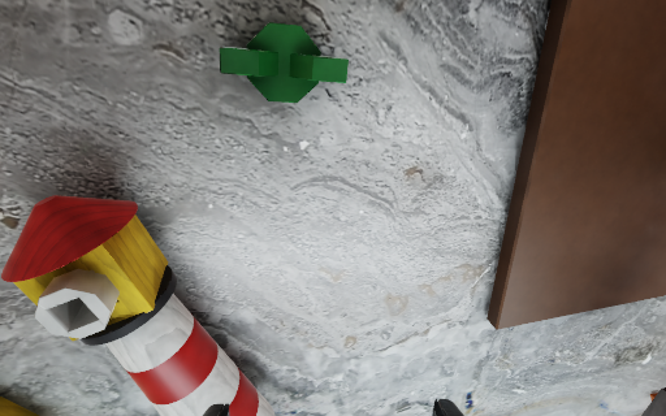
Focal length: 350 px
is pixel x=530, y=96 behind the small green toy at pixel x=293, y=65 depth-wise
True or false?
true
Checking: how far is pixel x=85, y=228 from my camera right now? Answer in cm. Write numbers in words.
eleven centimetres
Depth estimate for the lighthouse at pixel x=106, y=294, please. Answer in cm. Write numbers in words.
eleven centimetres
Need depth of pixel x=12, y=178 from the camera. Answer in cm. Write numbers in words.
thirteen centimetres
